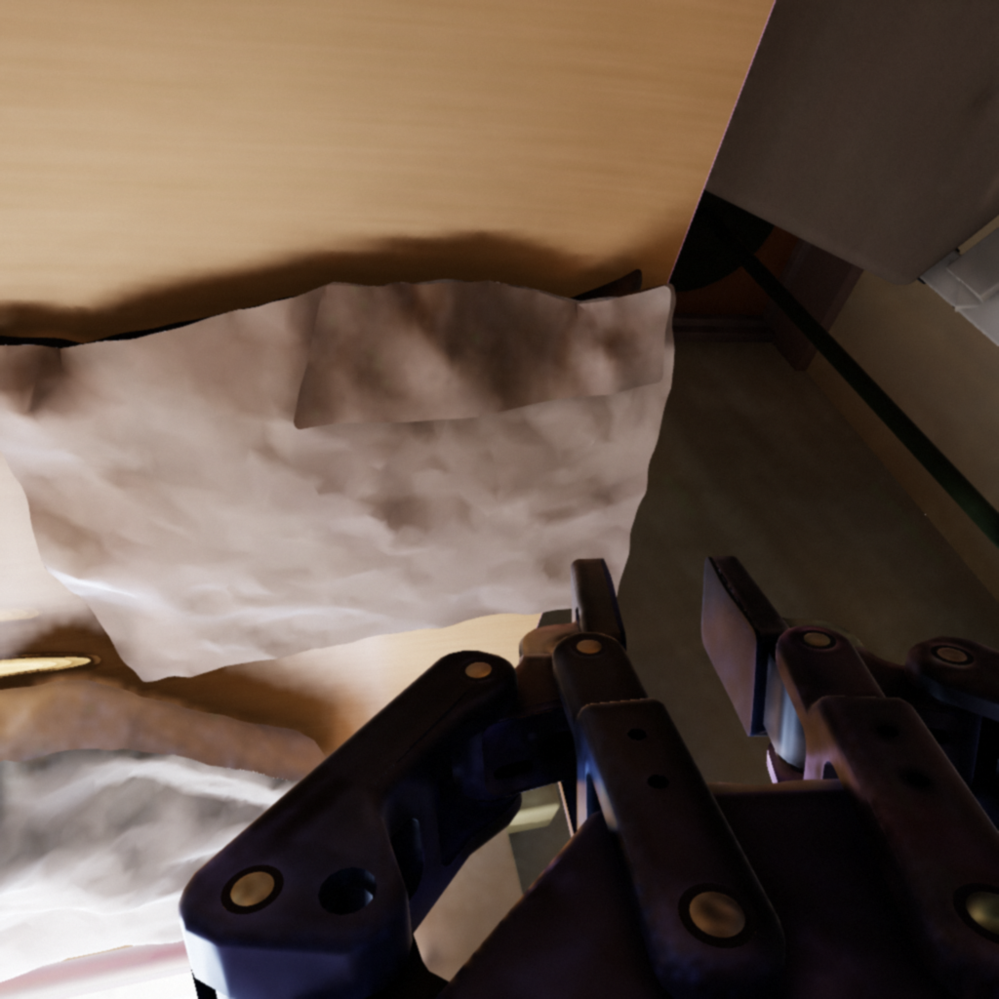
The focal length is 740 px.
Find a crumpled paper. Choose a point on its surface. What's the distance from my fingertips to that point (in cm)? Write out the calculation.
Where the fingertips would meet: at (652, 596), depth ≈ 16.9 cm
Crumpled paper: at (244, 443), depth ≈ 17.1 cm
Forward = object depth - fingertip depth = 17.1 - 16.9 = 0.2 cm
Right of the fingertips ≈ -9.3 cm
Down from the fingertips ≈ -3.5 cm
Straight-line distance = √(forward² + right² + down²) = √(0.2² + (-9.3)² + (-3.5)²) = 9.9 cm
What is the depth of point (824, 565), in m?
0.858
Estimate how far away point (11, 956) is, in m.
0.285
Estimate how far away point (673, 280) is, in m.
1.087
